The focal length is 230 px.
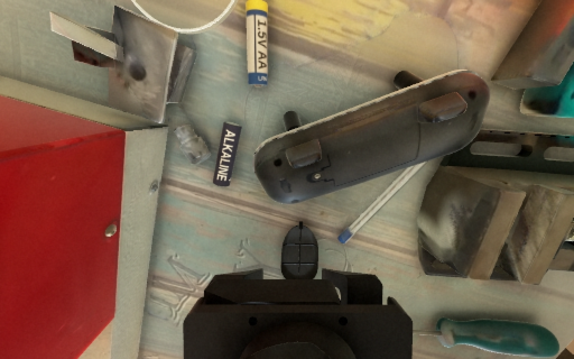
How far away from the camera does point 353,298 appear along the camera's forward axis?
131mm

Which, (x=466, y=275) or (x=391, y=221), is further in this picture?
(x=391, y=221)

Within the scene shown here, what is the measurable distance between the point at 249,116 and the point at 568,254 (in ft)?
0.858

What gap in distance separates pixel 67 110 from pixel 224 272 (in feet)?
0.558

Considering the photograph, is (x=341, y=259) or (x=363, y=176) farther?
(x=341, y=259)

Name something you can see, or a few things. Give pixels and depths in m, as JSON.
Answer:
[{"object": "pen", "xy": [403, 180], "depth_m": 0.183}, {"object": "teal screwdriver", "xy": [509, 337], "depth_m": 0.212}, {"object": "black rounded gadget", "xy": [403, 127], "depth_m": 0.134}]

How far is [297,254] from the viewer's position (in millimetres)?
212

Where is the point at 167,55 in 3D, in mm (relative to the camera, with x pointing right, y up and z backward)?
(-70, 73, -134)

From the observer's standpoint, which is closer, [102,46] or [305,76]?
[102,46]

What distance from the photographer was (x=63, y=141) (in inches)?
3.71

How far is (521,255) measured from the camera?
15.8cm

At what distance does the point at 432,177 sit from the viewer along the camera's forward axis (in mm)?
189

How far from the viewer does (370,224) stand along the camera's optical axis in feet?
0.670

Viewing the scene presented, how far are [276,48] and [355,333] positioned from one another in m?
0.176

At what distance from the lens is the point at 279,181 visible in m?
0.148

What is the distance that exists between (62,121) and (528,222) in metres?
0.283

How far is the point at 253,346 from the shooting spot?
9.7 centimetres

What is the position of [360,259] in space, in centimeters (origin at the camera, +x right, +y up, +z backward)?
(6.9, -7.5, -21.6)
